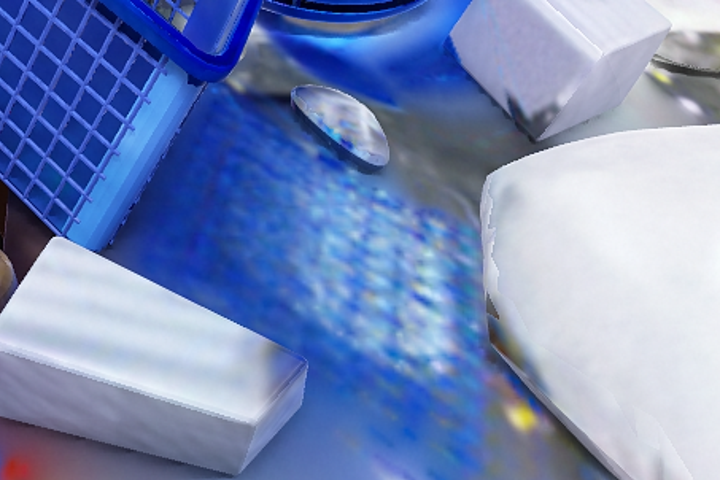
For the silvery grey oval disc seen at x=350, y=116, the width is 4.1 cm.
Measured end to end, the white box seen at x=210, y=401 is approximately 13.8 cm.
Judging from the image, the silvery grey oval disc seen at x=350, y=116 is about 8.9 cm long.
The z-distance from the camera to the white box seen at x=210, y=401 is 25.0 cm.
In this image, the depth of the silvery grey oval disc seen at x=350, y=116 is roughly 42.9 cm.
